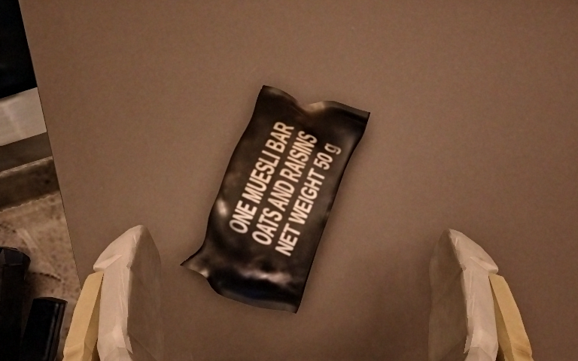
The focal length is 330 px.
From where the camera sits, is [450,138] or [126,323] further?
[450,138]

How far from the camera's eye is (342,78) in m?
0.191

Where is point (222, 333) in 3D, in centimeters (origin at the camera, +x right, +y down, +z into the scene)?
(-3.5, 8.1, 17.4)

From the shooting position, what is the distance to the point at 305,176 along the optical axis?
168mm

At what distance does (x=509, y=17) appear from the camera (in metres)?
0.191

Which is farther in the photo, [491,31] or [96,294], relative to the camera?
[491,31]

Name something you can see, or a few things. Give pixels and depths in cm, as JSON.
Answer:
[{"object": "black wrapped snack bar", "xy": [270, 244], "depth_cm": 16.5}]

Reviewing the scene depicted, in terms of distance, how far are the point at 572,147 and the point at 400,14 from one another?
12.0 cm

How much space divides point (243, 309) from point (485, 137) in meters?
0.163

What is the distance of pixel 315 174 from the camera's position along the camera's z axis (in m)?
0.168

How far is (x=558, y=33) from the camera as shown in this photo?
18.9 cm

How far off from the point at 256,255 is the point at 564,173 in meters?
0.171

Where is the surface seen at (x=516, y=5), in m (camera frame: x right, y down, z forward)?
(0.133, -0.102, 0.192)

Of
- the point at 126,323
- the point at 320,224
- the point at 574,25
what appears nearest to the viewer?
the point at 126,323

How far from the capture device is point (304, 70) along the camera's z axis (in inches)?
7.57

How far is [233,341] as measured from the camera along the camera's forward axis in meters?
0.173

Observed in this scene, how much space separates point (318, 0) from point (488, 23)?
0.100 m

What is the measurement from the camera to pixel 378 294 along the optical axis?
0.568 feet
